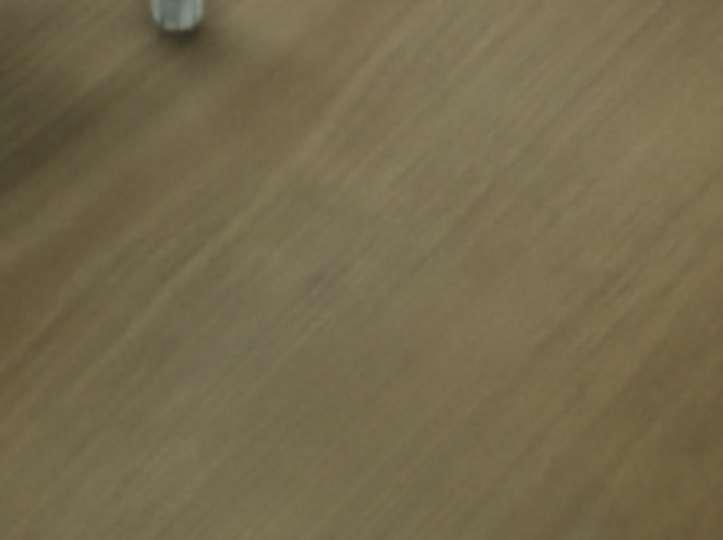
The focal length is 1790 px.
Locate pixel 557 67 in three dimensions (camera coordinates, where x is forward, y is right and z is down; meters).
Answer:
(0.665, 0.073, -0.075)

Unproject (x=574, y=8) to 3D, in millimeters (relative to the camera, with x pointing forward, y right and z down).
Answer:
(681, 81, -100)

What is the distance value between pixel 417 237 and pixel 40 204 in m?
0.132

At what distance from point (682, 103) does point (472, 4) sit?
8.7cm

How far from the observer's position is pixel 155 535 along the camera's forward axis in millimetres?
558

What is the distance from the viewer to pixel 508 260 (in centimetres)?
61.9

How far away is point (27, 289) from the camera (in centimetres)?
60.2

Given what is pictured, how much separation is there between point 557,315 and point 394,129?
3.69 inches

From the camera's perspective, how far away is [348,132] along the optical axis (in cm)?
64.4

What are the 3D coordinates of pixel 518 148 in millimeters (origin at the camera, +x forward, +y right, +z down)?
(644, 56, -44)

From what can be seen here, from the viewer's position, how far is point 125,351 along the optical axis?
591 mm

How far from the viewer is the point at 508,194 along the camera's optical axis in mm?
633

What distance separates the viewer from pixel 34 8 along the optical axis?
0.667 metres

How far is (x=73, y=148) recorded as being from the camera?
0.634m

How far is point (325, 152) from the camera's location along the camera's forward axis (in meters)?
0.639
